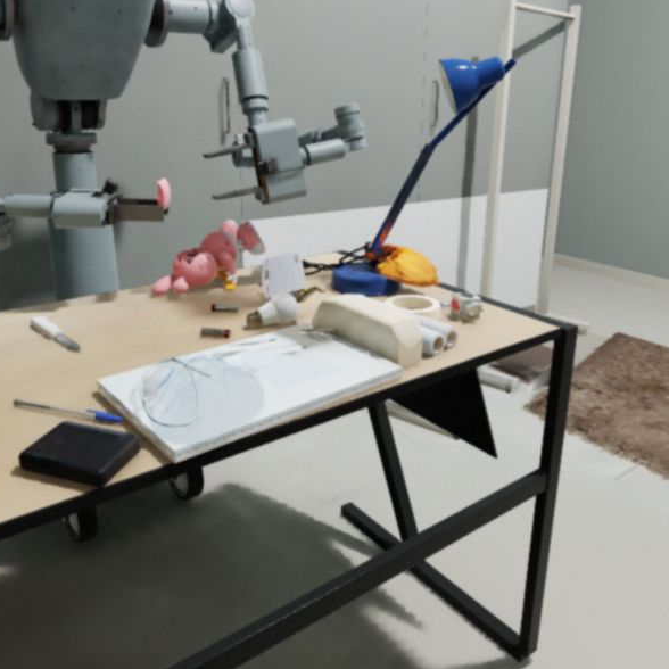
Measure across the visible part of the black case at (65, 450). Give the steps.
Real size ≈ 11.1 cm
Edges: (32, 444), (127, 463)
Size in the image = √((127 - 32)² + (463 - 444)²) = 97 px
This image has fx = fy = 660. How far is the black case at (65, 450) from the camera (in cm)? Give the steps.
Distance from the camera = focal length × real size / size in the image = 660 × 11.1 / 97 = 75.5 cm
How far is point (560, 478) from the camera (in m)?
2.07
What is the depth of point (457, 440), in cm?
227.7
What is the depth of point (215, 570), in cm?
166.2
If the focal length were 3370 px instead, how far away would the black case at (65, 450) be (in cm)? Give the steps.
Distance from the camera = focal length × real size / size in the image = 3370 × 11.1 / 97 = 385.6 cm
